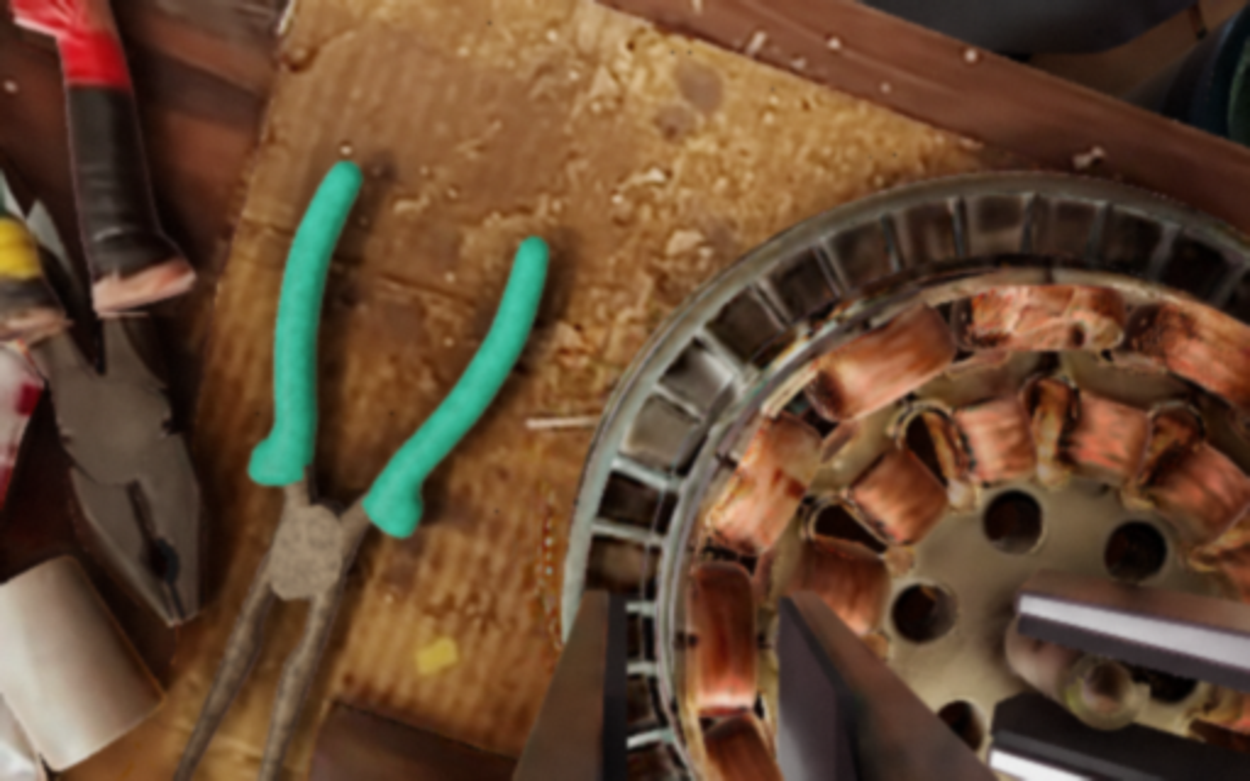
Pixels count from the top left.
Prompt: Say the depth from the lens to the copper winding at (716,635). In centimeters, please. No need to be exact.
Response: I'd estimate 19 cm.

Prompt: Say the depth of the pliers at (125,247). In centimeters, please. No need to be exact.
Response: I'd estimate 25 cm.

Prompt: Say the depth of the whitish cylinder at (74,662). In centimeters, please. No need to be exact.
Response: I'd estimate 24 cm.

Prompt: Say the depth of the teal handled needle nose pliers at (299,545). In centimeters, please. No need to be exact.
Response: I'd estimate 25 cm.

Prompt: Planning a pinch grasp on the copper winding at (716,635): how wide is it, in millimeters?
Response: 13 mm wide.

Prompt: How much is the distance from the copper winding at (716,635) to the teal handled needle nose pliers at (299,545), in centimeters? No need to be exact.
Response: About 11 cm.

